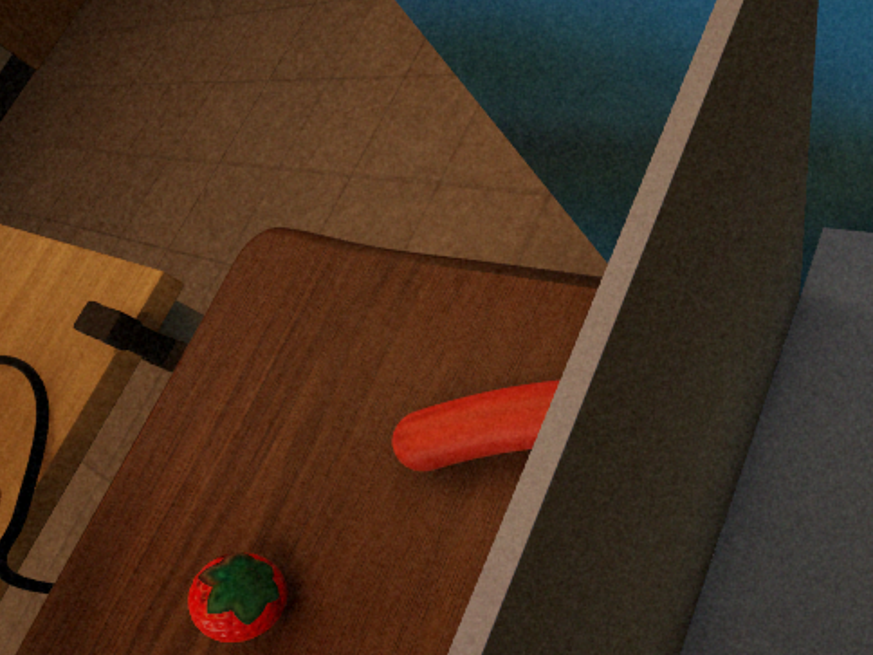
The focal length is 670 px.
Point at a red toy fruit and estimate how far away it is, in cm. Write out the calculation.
Position in the image: (240, 580)
Edges: (237, 552), (237, 641)
Apparent span = 641 - 552 = 89 px
Real span ~ 3.7 cm
Distance from the camera = focal length * real span / apparent span = 670 * 3.7 / 89 = 27.9 cm
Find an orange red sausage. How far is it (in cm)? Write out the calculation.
Position in the image: (469, 428)
Edges: (471, 395), (485, 456)
Apparent span = sqrt((485 - 471)**2 + (456 - 395)**2) = 63 px
Real span ~ 2.5 cm
Distance from the camera = focal length * real span / apparent span = 670 * 2.5 / 63 = 26.6 cm
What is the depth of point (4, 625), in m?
1.588
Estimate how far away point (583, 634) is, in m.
0.125
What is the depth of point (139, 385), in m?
1.723
